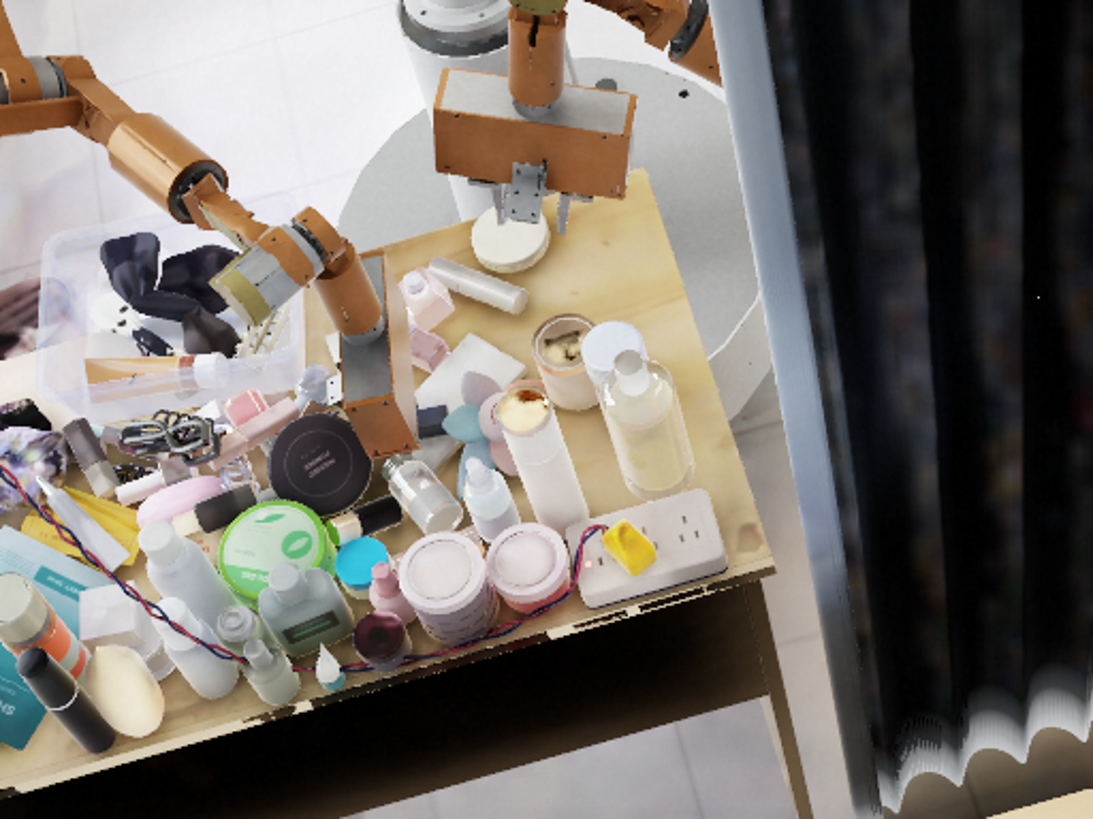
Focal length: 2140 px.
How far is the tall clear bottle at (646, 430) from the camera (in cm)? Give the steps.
Physical span ≈ 6.1 cm
Opposite edges: (612, 440), (682, 421)
Span in the image = √((682 − 612)² + (440 − 421)²) = 73 px
Distance = focal length × physical span ÷ span in the image = 2140 × 6.1 ÷ 73 = 178.8 cm
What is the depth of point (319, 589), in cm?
179.1
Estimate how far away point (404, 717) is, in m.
1.950
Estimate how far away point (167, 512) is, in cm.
192.0
